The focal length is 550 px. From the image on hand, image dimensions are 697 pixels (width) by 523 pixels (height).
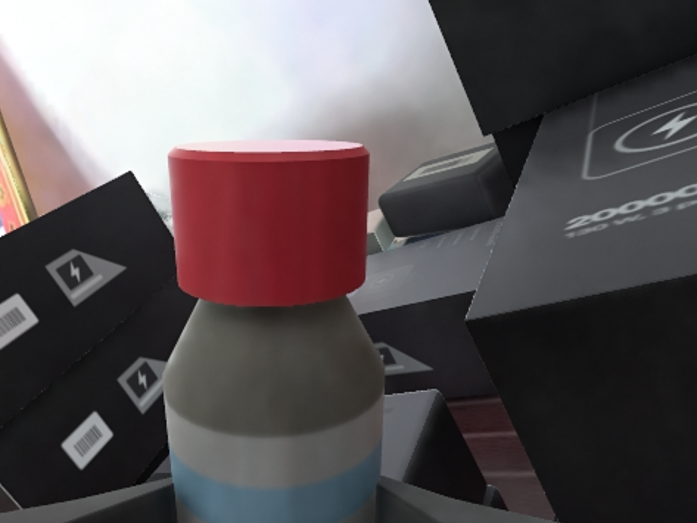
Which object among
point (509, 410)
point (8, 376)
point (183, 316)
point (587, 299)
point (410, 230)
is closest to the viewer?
point (587, 299)

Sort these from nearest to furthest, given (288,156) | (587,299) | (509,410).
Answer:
(288,156) → (587,299) → (509,410)

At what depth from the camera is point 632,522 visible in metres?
0.14

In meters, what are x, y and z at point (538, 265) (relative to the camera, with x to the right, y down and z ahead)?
(0.046, 0.001, 0.140)

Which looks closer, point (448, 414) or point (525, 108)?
point (448, 414)

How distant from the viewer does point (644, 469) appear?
133 millimetres

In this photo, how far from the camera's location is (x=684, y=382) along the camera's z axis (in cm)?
11.9

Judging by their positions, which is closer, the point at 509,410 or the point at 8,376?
the point at 509,410

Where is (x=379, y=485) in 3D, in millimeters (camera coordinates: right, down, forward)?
(5, 34, 83)

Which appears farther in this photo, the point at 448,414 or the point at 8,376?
the point at 8,376

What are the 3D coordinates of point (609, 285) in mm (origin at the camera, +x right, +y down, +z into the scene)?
(53, 5, 118)

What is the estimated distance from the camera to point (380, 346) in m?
0.37

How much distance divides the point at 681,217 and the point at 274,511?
0.11 m

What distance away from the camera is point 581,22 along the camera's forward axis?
254 mm

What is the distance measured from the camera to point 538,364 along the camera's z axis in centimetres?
13.0

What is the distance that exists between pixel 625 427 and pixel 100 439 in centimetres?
25.9

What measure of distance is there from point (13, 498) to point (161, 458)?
9.6 centimetres

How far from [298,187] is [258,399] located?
0.091ft

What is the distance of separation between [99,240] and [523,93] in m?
0.25

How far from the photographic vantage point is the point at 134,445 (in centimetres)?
30.2

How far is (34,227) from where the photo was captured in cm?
28.9

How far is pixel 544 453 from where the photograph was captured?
0.466 ft
